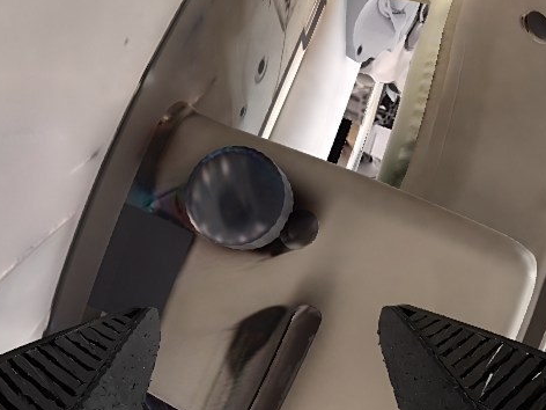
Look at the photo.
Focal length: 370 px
- depth of the sewing machine lever
- approximately 13 cm
- Width of the sewing machine dial please.
- approximately 4 cm
- How far away does the sewing machine dial sit from the point where this was shot?
- approximately 14 cm
